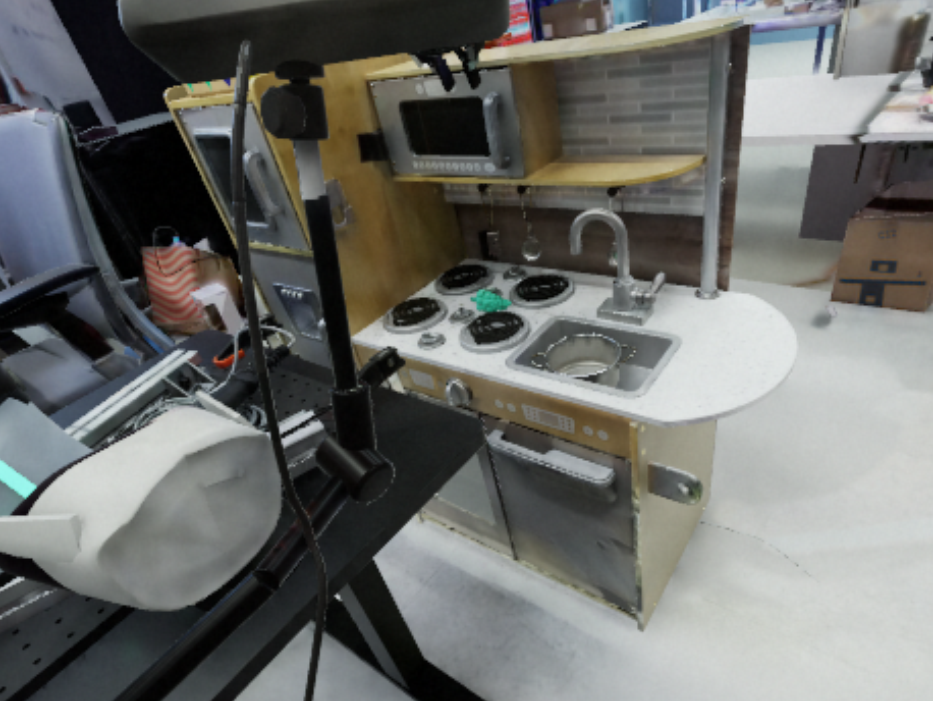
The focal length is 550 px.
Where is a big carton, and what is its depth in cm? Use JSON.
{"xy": [905, 225], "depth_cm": 168.8}
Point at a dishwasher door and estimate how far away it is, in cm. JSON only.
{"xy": [589, 522], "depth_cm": 101.4}
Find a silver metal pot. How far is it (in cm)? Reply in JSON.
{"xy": [567, 351], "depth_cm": 99.2}
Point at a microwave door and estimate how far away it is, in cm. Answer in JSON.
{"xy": [449, 137], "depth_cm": 97.6}
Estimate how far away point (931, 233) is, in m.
1.663
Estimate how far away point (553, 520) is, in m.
1.085
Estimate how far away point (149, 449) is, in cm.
37.4
